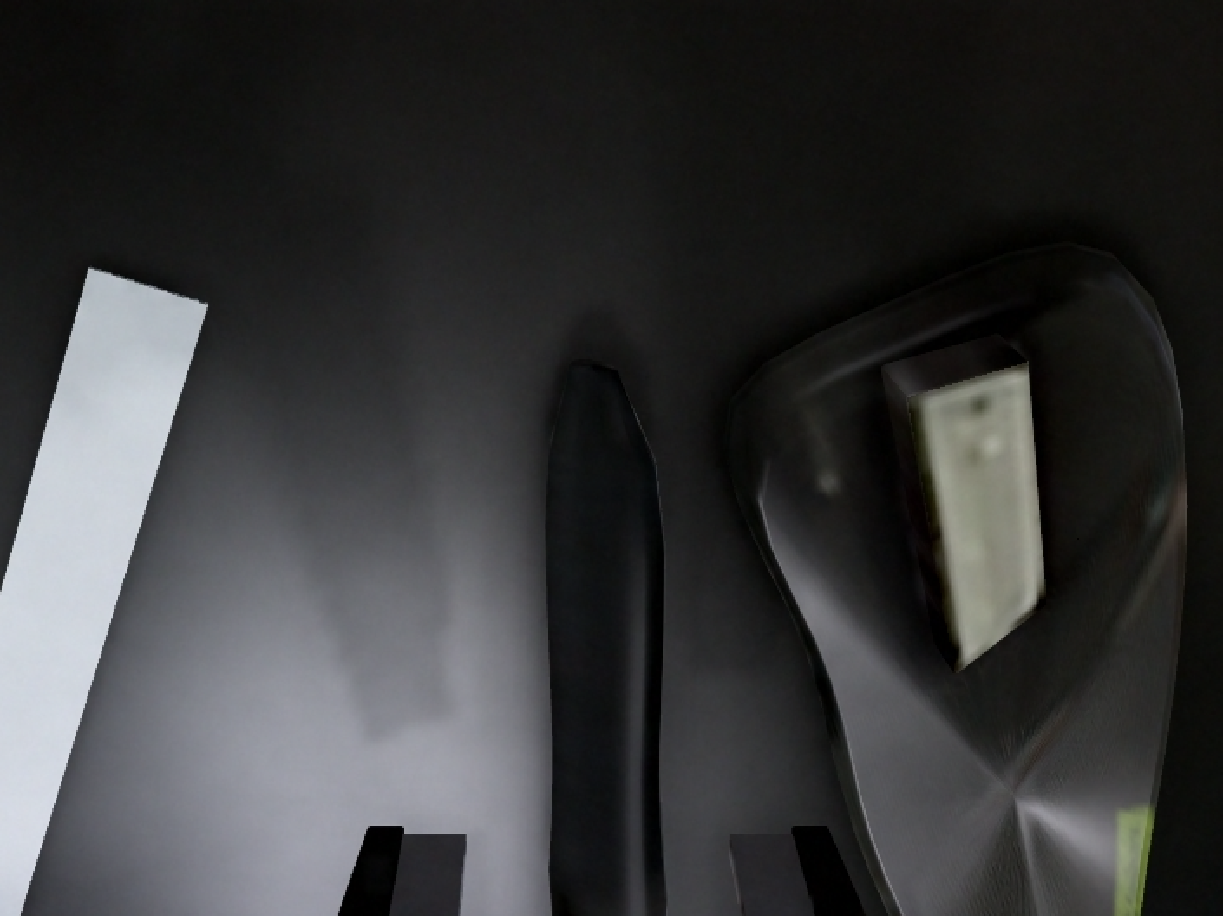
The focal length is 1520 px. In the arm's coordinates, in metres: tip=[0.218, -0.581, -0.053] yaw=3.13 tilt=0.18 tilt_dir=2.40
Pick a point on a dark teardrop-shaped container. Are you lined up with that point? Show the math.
Dark teardrop-shaped container: at (958, 469)
Where the gripper would land: (577, 811)
Offset right in the picture ≈ 0.042 m
Offset up in the picture ≈ 0.051 m
Picture right, in the arm's axes = (cos(yaw), sin(yaw)) = (cos(3.13), sin(3.13)) = (-1.000, 0.012)
Picture up, in the arm's axes = (-sin(yaw), cos(yaw)) = (-0.012, -1.000)
Move = offset right × picture right + offset up × picture up = 0.042 × (-1.000, 0.012) + 0.051 × (-0.012, -1.000) = (-0.043, -0.050) m
New position = tip + move = (0.218, -0.581) + (-0.043, -0.050) = (0.175, -0.631) m
Length of the move = √((-0.043)² + (-0.050)²) = 0.066 m
Lined up (within 0.02 m)? 0.066 ≥ 0.02, so no
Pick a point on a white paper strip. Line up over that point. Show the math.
White paper strip: at (25, 753)
Where the gripper would land: (577, 811)
Offset right in the picture ≈ -0.070 m
Offset up in the picture ≈ 0.011 m
Picture right, in the arm's axes = (cos(yaw), sin(yaw)) = (cos(3.13), sin(3.13)) = (-1.000, 0.012)
Picture up, in the arm's axes = (-sin(yaw), cos(yaw)) = (-0.012, -1.000)
Move = offset right × picture right + offset up × picture up = -0.070 × (-1.000, 0.012) + 0.011 × (-0.012, -1.000) = (0.070, -0.012) m
New position = tip + move = (0.218, -0.581) + (0.070, -0.012) = (0.288, -0.593) m
Length of the move = √(0.070² + (-0.012)²) = 0.071 m
Lined up before moving (within 0.02 m)? 0.071 ≥ 0.02, so no
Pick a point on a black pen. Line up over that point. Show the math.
Black pen: at (609, 531)
Where the gripper would land: (577, 811)
Offset right in the picture ≈ 0.003 m
Offset up in the picture ≈ 0.043 m
Picture right, in the arm's axes = (cos(yaw), sin(yaw)) = (cos(3.13), sin(3.13)) = (-1.000, 0.012)
Picture up, in the arm's axes = (-sin(yaw), cos(yaw)) = (-0.012, -1.000)
Move = offset right × picture right + offset up × picture up = 0.003 × (-1.000, 0.012) + 0.043 × (-0.012, -1.000) = (-0.004, -0.043) m
New position = tip + move = (0.218, -0.581) + (-0.004, -0.043) = (0.214, -0.624) m
Length of the move = √((-0.004)² + (-0.043)²) = 0.043 m
Lined up before moving (within 0.02 m)? 0.043 ≥ 0.02, so no
